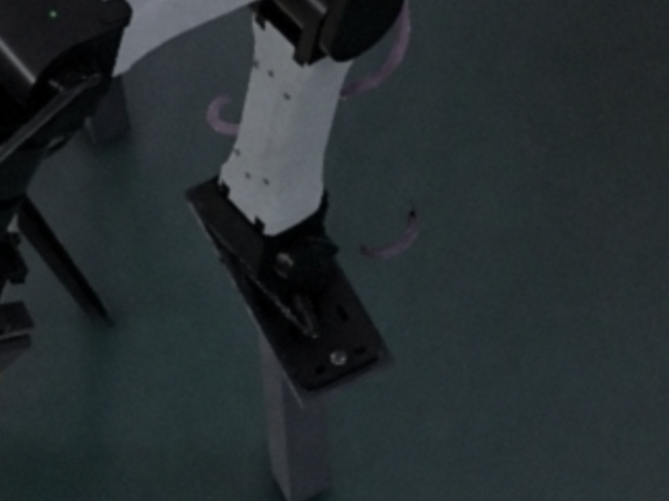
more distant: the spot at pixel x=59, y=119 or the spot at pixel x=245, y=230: spot at pixel x=245, y=230
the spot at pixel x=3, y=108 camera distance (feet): 4
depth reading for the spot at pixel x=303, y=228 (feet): 5
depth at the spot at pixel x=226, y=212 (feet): 5
